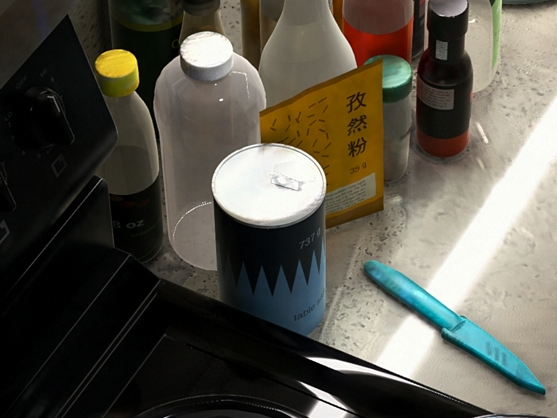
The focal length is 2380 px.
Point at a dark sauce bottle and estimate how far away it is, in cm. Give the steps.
Pixel: (438, 122)
Endpoints: (416, 94), (472, 95)
Apparent size = sqrt((472 - 416)**2 + (95 - 94)**2) = 56 px
Real size ~ 4.6 cm
Distance from the camera = focal length * real size / apparent size = 2380 * 4.6 / 56 = 195.5 cm
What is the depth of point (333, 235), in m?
1.947
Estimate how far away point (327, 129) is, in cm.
186.5
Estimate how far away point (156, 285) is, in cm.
183.8
